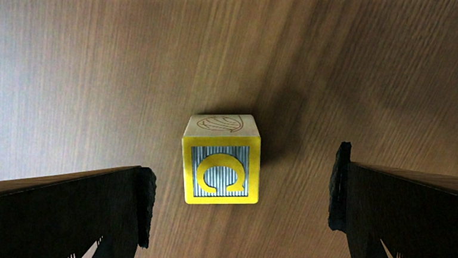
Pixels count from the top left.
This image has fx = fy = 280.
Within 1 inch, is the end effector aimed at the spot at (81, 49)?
No.

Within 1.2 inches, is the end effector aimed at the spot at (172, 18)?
No.

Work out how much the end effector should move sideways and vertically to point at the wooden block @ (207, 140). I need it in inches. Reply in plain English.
Move 0.4 inches to the left and 0.4 inches up to align with the wooden block @ (207, 140).

